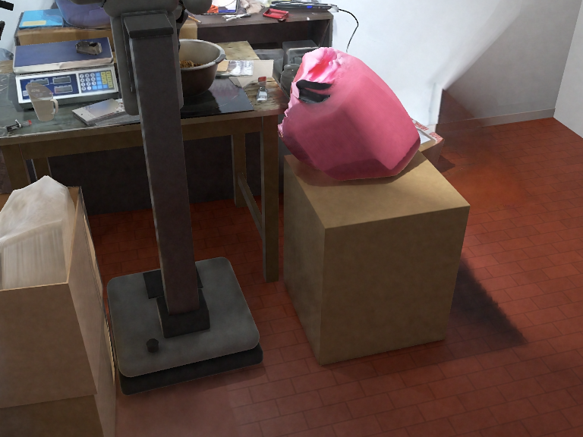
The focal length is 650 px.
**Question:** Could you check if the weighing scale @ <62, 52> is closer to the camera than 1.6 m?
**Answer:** No

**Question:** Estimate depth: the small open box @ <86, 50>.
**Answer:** Its depth is about 2.28 m.

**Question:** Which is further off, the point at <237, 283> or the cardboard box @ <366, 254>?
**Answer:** Looks like the point at <237, 283>.

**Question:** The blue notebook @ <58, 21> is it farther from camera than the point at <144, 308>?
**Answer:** Yes

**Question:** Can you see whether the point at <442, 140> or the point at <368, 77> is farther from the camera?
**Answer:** The point at <442, 140> is further.

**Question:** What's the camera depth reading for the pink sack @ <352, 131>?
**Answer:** About 2.10 m.

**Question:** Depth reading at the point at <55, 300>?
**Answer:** Estimated at 1.55 m.

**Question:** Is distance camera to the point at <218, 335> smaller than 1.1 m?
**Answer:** No

